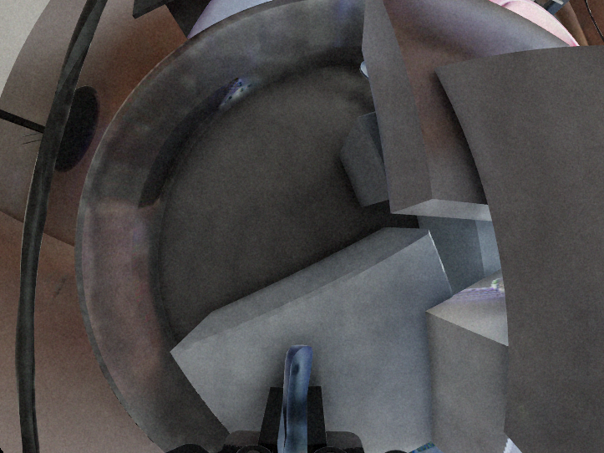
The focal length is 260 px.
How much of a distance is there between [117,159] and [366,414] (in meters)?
0.190

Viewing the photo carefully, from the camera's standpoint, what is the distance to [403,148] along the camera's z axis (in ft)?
0.246

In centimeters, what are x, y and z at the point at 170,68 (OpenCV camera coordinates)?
(-6.9, -8.1, 10.6)

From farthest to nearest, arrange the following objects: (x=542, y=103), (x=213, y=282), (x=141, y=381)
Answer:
(x=213, y=282), (x=141, y=381), (x=542, y=103)

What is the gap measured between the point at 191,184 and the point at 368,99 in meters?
0.147

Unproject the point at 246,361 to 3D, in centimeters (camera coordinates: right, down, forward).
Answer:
(-2.6, 6.3, 10.9)

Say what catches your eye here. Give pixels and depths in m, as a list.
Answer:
- small grey carton (364, 160): 0.128 m

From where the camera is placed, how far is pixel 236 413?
11.0 centimetres

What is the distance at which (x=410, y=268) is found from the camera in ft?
0.355

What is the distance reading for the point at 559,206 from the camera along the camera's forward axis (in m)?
0.034

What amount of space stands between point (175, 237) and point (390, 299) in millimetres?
153

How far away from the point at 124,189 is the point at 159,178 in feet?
0.115

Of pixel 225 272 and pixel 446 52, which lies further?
pixel 225 272

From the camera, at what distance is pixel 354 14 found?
0.399 feet

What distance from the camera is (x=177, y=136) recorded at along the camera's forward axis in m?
0.158

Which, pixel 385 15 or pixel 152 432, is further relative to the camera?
pixel 152 432

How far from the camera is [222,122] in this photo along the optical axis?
178mm

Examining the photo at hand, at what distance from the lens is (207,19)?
23.7 centimetres
